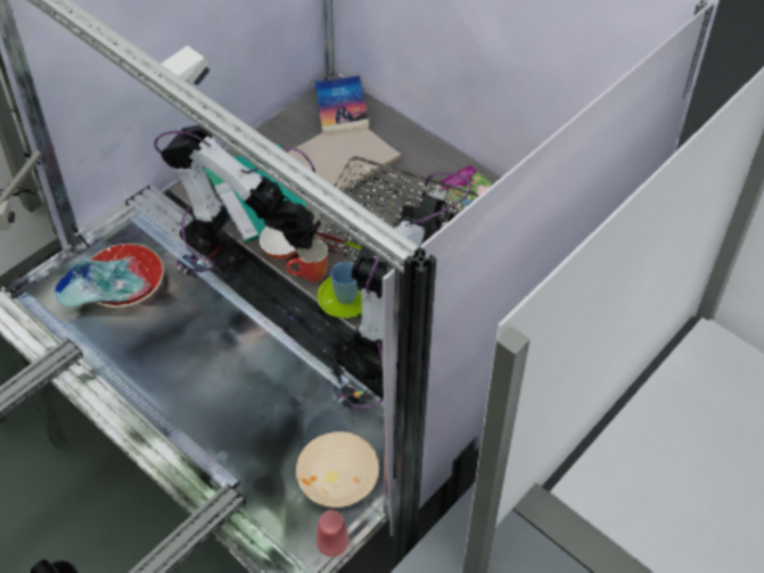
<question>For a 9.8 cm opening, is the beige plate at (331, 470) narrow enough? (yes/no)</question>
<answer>no</answer>
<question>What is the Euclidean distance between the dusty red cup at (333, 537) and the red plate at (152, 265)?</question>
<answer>98 cm</answer>
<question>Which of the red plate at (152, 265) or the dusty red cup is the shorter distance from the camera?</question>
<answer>the dusty red cup</answer>
